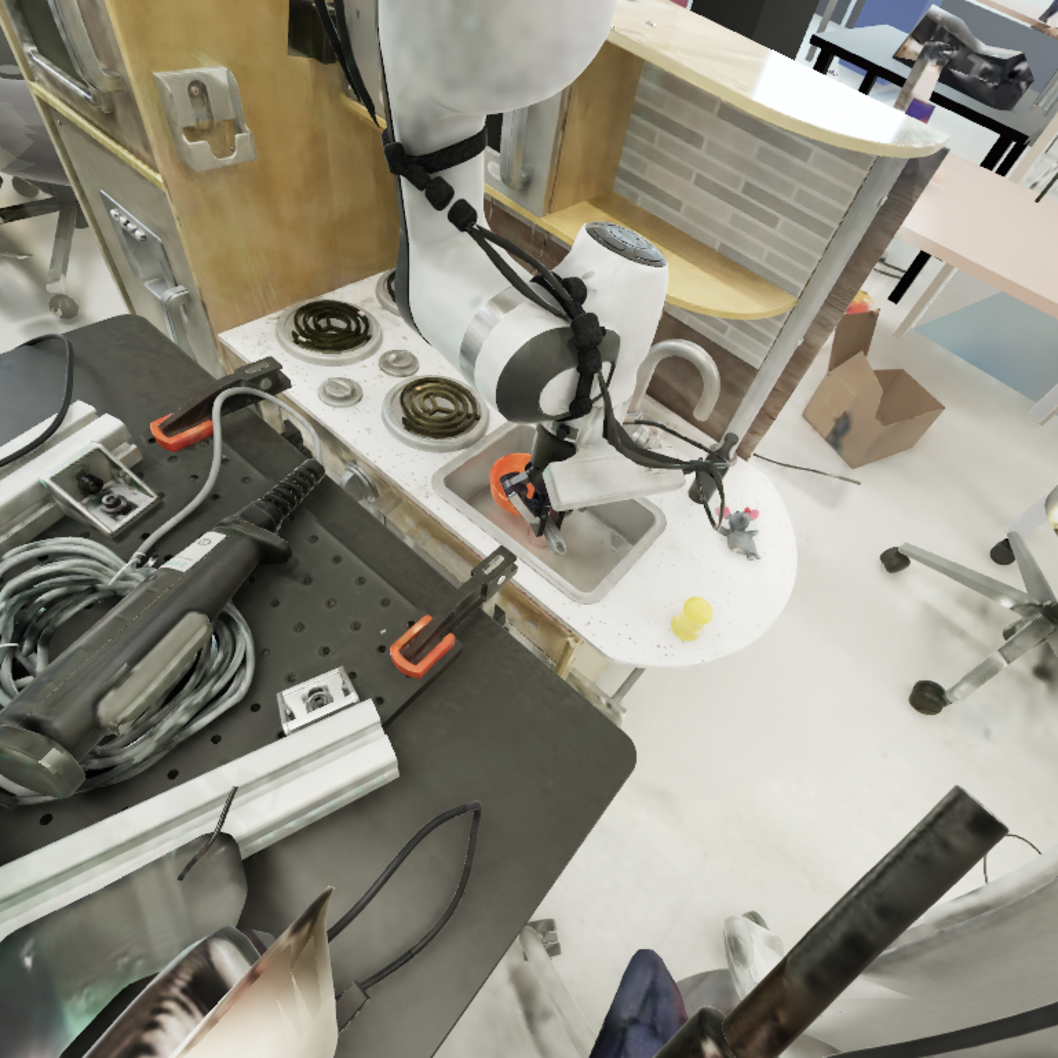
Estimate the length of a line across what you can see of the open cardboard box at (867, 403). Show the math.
Physical span ≈ 39.0 cm
Edges: (831, 348), (899, 451)
Span in the image = √((899 - 831)² + (451 - 348)²) = 123 px
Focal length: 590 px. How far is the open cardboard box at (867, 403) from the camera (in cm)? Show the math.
Distance = focal length · physical span / span in the image = 590 · 39.0 / 123 = 187.1 cm
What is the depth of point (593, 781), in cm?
39.0
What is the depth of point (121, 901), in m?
0.260
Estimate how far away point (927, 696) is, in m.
1.297
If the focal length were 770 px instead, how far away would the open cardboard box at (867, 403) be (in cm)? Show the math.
Distance = focal length · physical span / span in the image = 770 · 39.0 / 123 = 244.1 cm
